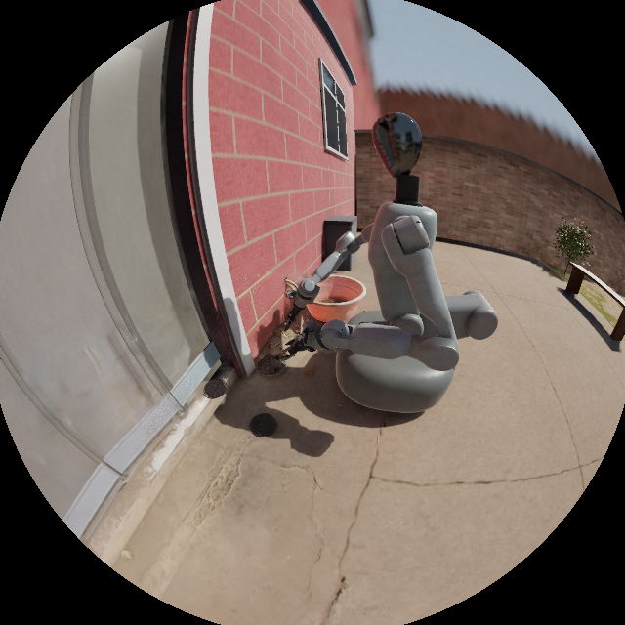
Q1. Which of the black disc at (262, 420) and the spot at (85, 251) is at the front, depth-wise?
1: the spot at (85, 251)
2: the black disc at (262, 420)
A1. 1

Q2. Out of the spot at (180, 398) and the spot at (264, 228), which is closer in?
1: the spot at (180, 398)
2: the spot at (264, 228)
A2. 1

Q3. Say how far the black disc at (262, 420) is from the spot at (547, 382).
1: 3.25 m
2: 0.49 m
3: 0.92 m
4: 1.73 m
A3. 4

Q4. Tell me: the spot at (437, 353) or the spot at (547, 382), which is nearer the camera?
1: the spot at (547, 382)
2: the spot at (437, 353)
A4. 2

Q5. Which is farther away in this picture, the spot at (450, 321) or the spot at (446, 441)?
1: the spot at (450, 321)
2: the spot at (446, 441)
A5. 2

